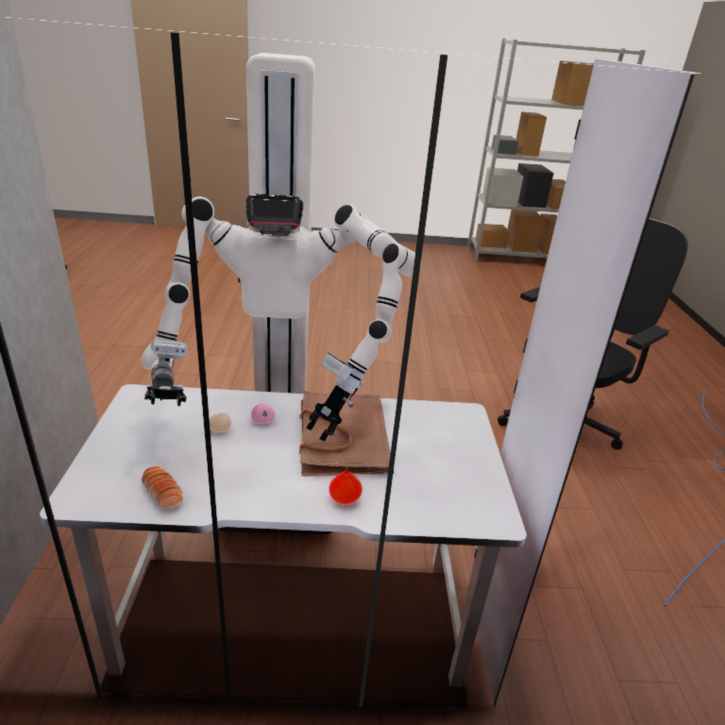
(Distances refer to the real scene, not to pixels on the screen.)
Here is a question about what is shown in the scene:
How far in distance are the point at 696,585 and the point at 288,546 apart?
5.329 feet

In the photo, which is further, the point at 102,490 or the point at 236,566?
the point at 236,566

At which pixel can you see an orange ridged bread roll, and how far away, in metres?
[156,485], 1.460 metres

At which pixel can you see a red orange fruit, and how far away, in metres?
[351,491], 1.465 metres

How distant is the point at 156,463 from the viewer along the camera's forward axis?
5.208 feet

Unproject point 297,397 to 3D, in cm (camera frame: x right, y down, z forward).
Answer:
(-21.4, 11.7, 190.9)

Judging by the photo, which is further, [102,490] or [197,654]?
[197,654]

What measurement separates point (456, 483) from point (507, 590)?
406mm

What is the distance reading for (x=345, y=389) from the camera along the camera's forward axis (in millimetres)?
1573

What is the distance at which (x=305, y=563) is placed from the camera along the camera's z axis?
7.365ft

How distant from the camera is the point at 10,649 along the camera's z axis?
1.866m

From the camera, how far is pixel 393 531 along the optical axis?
56.41 inches

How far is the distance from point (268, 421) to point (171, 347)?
1.213ft

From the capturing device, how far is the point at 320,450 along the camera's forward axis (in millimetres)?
1650

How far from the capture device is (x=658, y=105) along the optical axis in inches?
39.62

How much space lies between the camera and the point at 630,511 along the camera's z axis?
2.625 m

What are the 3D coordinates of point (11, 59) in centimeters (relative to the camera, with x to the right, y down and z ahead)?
(-112.0, -96.6, 184.5)

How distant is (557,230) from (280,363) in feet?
3.639

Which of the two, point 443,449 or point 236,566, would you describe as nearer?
point 443,449
